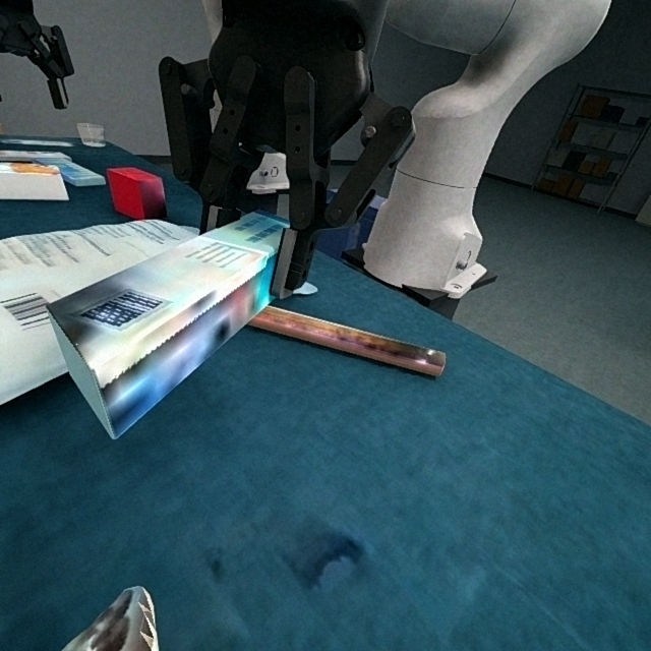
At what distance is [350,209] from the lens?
0.588ft

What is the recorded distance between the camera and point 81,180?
0.656 m

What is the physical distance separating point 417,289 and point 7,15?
642 mm

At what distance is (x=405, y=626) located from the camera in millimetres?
188

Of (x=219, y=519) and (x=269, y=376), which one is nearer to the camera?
(x=219, y=519)

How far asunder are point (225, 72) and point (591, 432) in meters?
0.395

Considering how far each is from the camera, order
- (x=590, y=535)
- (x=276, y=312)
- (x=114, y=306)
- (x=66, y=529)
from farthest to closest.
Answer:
(x=276, y=312) → (x=590, y=535) → (x=66, y=529) → (x=114, y=306)

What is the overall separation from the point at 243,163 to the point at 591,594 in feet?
1.026

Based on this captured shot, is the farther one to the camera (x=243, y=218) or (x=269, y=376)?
(x=269, y=376)

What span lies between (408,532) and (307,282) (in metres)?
0.334

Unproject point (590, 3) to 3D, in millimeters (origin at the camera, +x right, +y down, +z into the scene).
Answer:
(272, -331, 387)

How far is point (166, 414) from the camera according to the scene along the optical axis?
27.3 centimetres

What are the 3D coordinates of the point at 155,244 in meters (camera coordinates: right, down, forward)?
(-0.182, -0.086, 0.403)

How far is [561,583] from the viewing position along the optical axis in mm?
220

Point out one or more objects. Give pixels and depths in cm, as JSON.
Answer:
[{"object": "brown wooden rod", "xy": [344, 336], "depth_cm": 36.4}, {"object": "clear plastic cup", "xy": [85, 130], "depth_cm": 90.3}]

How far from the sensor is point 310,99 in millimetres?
168

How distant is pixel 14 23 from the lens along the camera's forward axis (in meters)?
0.494

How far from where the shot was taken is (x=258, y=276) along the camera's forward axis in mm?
187
